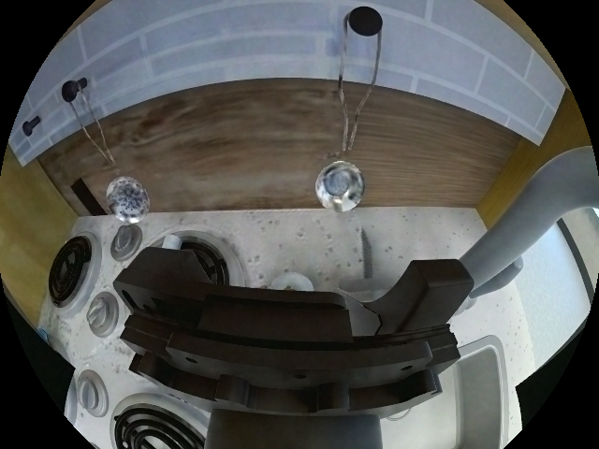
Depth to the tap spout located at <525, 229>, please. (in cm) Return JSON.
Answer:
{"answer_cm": 4.3}
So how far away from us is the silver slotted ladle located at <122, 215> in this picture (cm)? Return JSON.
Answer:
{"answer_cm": 15.6}
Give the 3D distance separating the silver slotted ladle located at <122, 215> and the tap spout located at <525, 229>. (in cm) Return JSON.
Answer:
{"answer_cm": 28.2}
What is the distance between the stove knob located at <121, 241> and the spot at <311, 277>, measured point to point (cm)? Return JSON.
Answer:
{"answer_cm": 22.2}
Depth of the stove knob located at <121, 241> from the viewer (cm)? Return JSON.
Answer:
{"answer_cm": 18.2}
